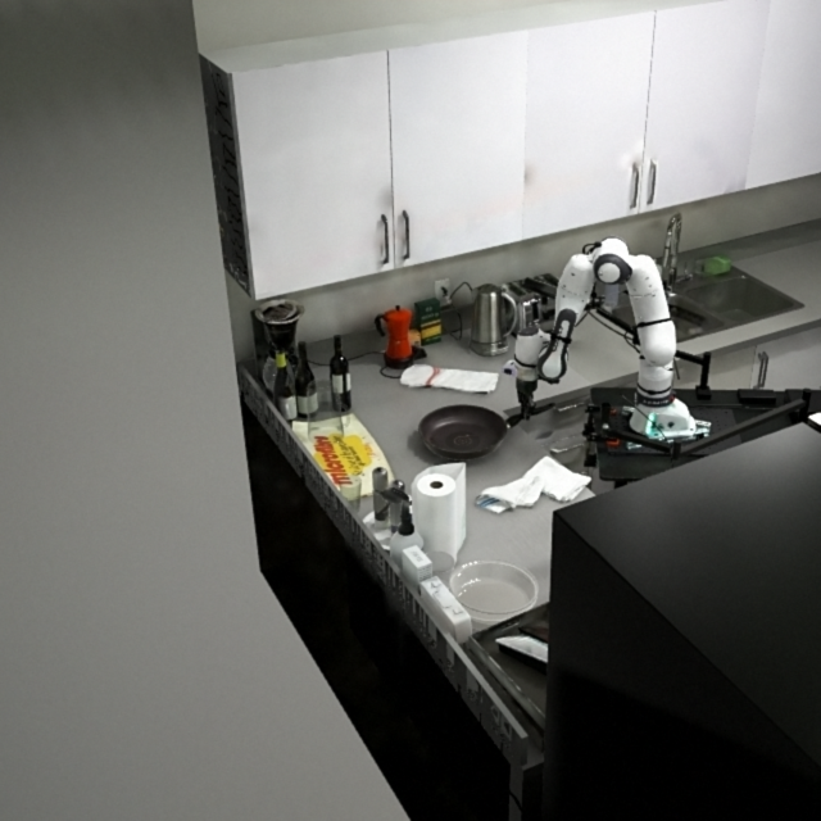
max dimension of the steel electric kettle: 1 foot
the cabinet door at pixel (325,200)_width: 2 feet
